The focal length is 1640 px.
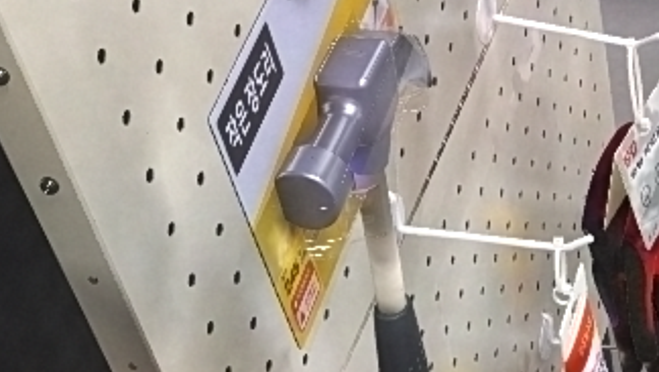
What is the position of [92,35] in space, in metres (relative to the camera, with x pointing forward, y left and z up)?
(0.576, 0.083, 0.053)

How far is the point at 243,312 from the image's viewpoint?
70.5 centimetres

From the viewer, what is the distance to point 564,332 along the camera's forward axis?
856mm

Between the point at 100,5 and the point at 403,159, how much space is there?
12.52 inches

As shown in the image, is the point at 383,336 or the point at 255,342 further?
the point at 255,342

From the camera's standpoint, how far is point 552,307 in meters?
1.168

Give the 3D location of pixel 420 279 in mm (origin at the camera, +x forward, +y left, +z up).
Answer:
(910, -50, -52)

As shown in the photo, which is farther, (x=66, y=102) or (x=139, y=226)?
(x=139, y=226)

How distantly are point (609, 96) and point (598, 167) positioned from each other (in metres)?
0.271

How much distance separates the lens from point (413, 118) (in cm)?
87.8

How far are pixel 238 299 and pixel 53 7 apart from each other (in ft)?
0.627

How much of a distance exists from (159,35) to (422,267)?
0.331 metres

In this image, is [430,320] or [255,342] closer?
[255,342]

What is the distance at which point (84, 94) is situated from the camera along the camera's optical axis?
1.885 feet

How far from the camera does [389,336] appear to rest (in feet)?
2.044

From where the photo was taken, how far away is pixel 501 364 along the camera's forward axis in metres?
1.065

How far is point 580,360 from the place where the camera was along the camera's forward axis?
34.50 inches

